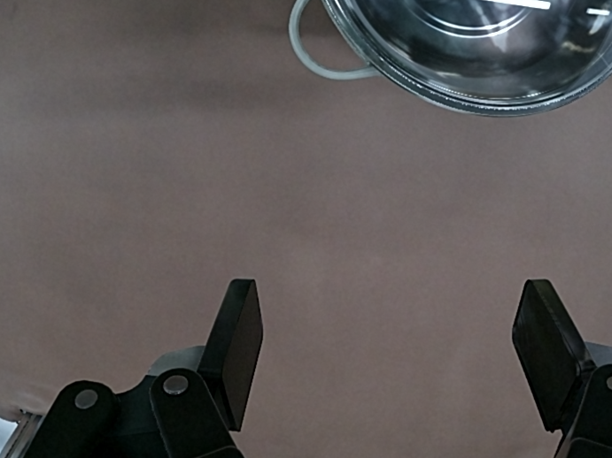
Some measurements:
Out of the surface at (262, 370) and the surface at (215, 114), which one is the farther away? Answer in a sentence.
Between the surface at (262, 370) and the surface at (215, 114), the object deeper in the scene is the surface at (262, 370).
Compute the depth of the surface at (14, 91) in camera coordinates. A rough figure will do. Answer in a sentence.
Along the camera's viewing axis, the surface at (14, 91) is 43 centimetres out.
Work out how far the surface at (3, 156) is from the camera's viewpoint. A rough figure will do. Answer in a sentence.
The surface at (3, 156) lies at roughly 47 centimetres from the camera.
